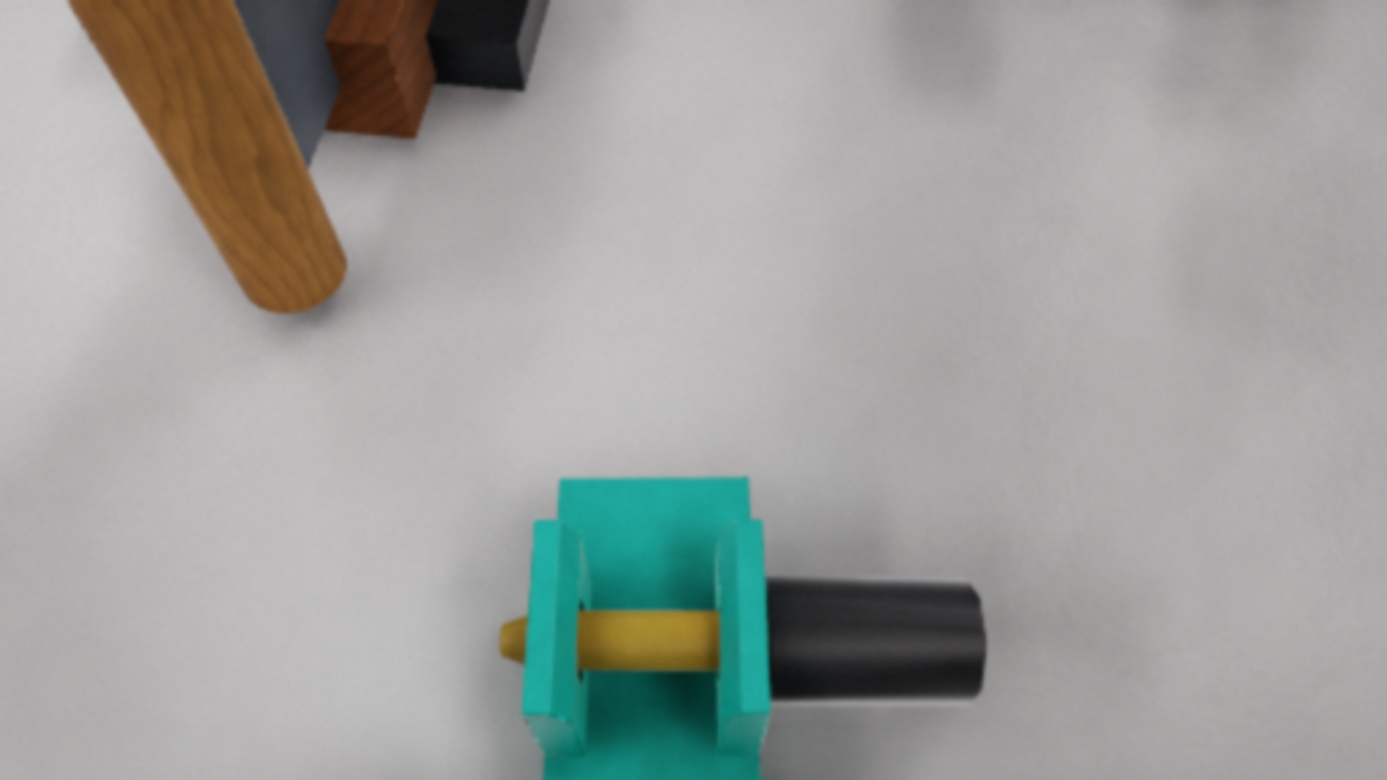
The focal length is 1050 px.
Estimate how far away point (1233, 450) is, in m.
0.205
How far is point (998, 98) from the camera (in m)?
0.248
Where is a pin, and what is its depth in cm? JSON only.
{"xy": [879, 632], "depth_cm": 13.4}
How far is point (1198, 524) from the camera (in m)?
0.197
